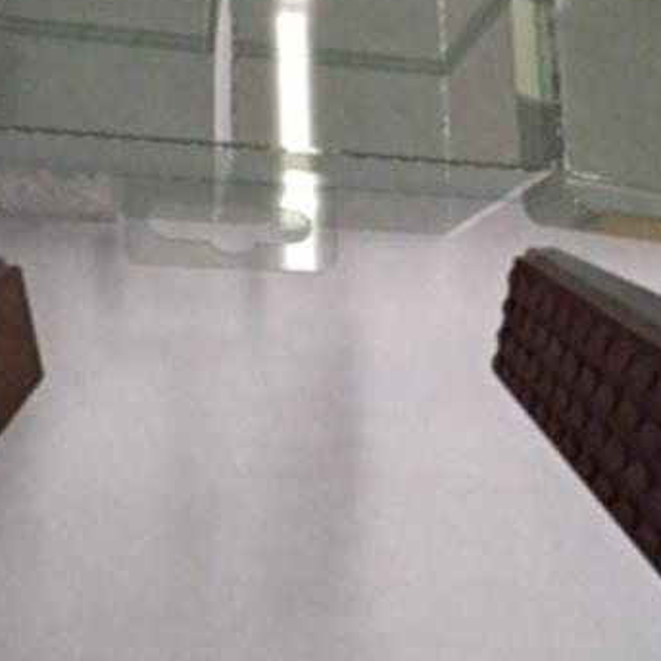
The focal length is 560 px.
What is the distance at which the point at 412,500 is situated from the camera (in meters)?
0.14

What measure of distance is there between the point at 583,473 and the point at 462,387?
0.08m

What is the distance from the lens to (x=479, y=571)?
0.14 meters

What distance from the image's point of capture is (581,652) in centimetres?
14.6

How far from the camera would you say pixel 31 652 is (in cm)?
10.9

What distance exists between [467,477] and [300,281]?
6.6 cm

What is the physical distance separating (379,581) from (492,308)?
0.08m

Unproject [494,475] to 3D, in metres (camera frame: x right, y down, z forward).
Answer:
(0.041, 0.038, 0.148)

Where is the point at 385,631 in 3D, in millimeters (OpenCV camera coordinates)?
(13, 73, 132)

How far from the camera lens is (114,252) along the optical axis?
13.0 cm

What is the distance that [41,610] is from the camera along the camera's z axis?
0.364 feet

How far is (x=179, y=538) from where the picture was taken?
0.12 meters

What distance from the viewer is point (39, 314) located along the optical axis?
12.2 cm

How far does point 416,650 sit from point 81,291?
118mm

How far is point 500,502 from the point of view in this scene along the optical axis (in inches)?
5.80

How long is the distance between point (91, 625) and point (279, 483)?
0.05m

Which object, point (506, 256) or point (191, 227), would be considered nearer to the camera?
point (191, 227)

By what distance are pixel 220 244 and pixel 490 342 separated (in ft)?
0.25

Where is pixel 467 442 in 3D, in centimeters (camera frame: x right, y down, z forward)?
(3.4, 2.9, 14.8)
